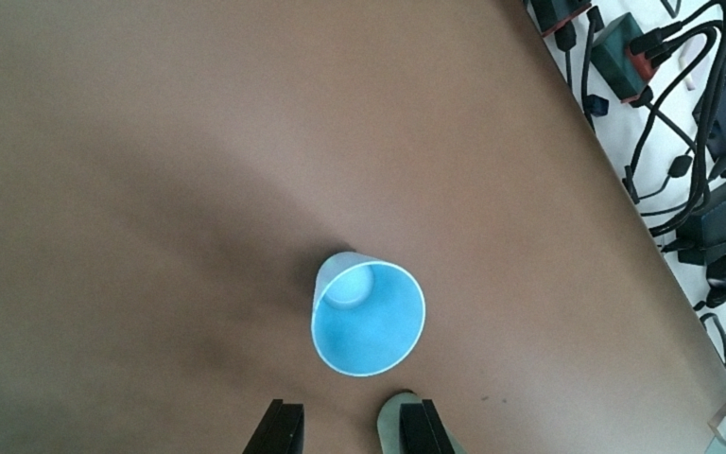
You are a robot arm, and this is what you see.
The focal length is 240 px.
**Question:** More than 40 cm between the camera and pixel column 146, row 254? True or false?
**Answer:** false

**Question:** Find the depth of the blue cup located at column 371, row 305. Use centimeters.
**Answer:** 22.4 cm

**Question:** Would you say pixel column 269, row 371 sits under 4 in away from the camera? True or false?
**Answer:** false

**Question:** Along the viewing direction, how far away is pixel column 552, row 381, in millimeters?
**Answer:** 337 mm

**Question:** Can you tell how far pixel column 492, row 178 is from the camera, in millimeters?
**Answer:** 273 mm

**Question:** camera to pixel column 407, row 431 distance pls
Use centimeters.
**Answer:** 9.4 cm

